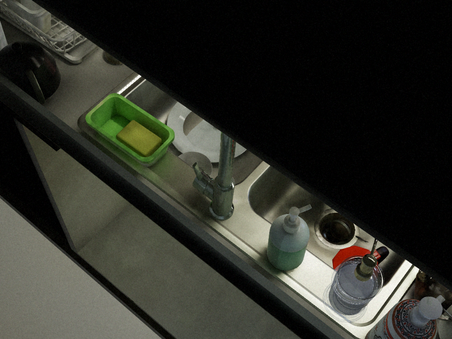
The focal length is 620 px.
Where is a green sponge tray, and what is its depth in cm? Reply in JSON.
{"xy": [111, 120], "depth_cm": 149.3}
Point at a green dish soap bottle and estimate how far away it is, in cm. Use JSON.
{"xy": [288, 248], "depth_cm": 121.0}
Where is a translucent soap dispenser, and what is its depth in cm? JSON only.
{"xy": [361, 270], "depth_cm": 113.2}
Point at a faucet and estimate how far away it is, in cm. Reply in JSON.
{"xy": [224, 192], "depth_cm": 127.8}
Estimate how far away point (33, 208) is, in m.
2.36
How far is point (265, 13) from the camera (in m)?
0.64
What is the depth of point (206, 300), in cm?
209.9
